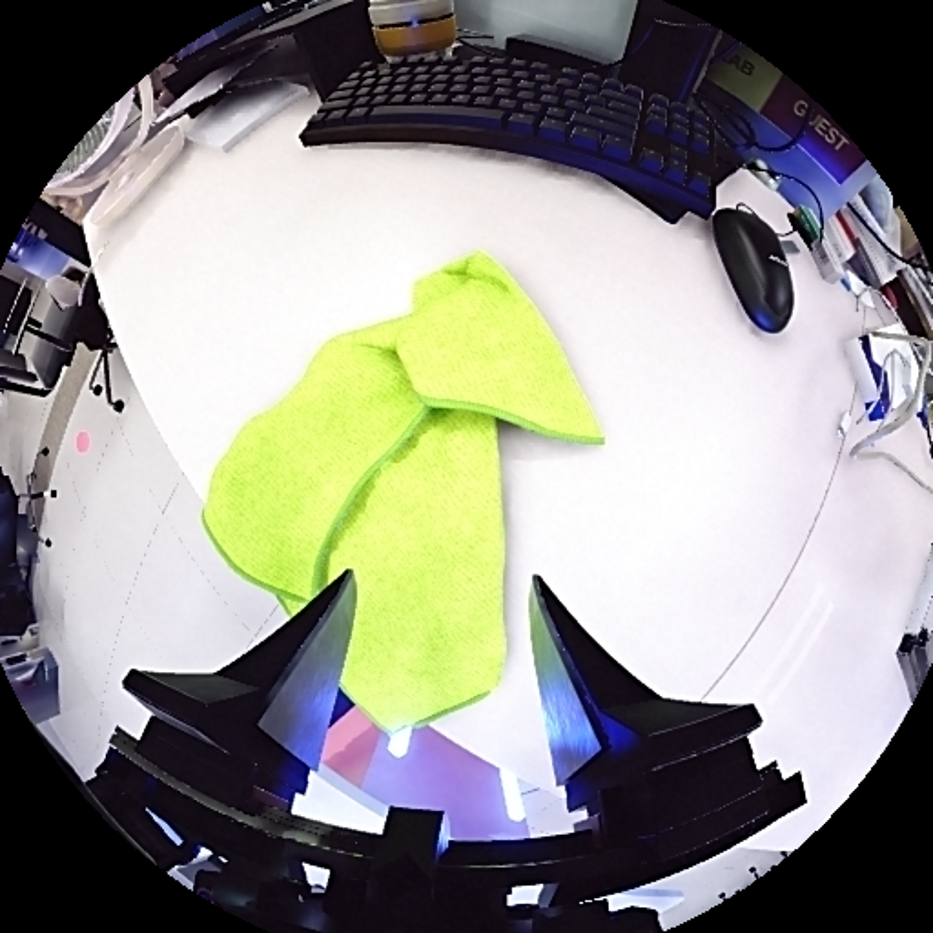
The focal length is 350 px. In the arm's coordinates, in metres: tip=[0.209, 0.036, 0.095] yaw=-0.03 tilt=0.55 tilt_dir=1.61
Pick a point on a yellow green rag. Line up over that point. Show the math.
Yellow green rag: at (303, 516)
Spot straight below the gripper: (453, 561)
Gap right in the image: about -0.081 m
Gap up in the image: about 0.018 m
Image right, in the arm's axes = (cos(yaw), sin(yaw)) = (cos(-0.03), sin(-0.03)) = (1.000, -0.030)
Image up, in the arm's axes = (-sin(yaw), cos(yaw)) = (0.030, 1.000)
Move = gap right * image right + gap up * image up = -0.081 * (1.000, -0.030) + 0.018 * (0.030, 1.000) = (-0.080, 0.020) m
Goal = tip + move = (0.209, 0.036) + (-0.080, 0.020) = (0.129, 0.056) m
Length of the move = sqrt((-0.080)^2 + 0.020^2) = 0.082 m
Lined up to begin with (within 0.02 m)? 0.082 >= 0.02, so no
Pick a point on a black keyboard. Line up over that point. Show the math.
Black keyboard: at (434, 106)
Spot straight below the gripper: (453, 561)
Gap right in the image: about -0.022 m
Gap up in the image: about 0.321 m
Image right, in the arm's axes = (cos(yaw), sin(yaw)) = (cos(-0.03), sin(-0.03)) = (1.000, -0.030)
Image up, in the arm's axes = (-sin(yaw), cos(yaw)) = (0.030, 1.000)
Move = gap right * image right + gap up * image up = -0.022 * (1.000, -0.030) + 0.321 * (0.030, 1.000) = (-0.012, 0.322) m
Goal = tip + move = (0.209, 0.036) + (-0.012, 0.322) = (0.197, 0.358) m
Length of the move = sqrt((-0.012)^2 + 0.322^2) = 0.322 m
Lined up to begin with (within 0.02 m)? 0.322 >= 0.02, so no
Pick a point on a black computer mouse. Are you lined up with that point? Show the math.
Black computer mouse: at (755, 245)
Spot straight below the gripper: (453, 561)
Gap right in the image: about 0.203 m
Gap up in the image: about 0.197 m
Image right, in the arm's axes = (cos(yaw), sin(yaw)) = (cos(-0.03), sin(-0.03)) = (1.000, -0.030)
Image up, in the arm's axes = (-sin(yaw), cos(yaw)) = (0.030, 1.000)
Move = gap right * image right + gap up * image up = 0.203 * (1.000, -0.030) + 0.197 * (0.030, 1.000) = (0.209, 0.191) m
Goal = tip + move = (0.209, 0.036) + (0.209, 0.191) = (0.418, 0.227) m
Length of the move = sqrt(0.209^2 + 0.191^2) = 0.283 m
Lined up (within 0.02 m)? 0.283 >= 0.02, so no
